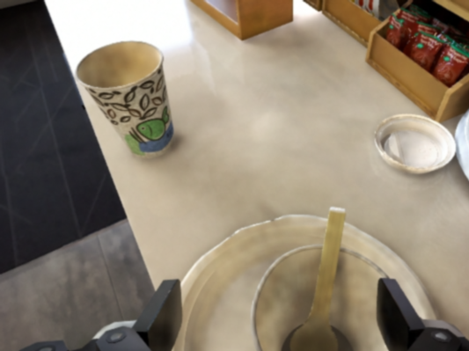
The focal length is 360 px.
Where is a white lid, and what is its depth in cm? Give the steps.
Pixel: (404, 150)
Endpoints: (375, 144), (455, 144)
Size in pixels = 455 - 375 = 80 px
Actual size ~ 9.2 cm
Distance from the camera = focal length * actual size / size in pixels = 360 * 9.2 / 80 = 41.4 cm
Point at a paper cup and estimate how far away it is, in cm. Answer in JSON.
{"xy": [129, 86], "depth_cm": 34.6}
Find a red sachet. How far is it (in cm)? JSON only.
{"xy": [394, 23], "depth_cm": 49.3}
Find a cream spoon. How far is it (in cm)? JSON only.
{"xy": [313, 329], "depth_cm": 26.7}
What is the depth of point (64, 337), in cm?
113.1
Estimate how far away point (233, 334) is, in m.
0.304
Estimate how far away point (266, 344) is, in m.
0.224
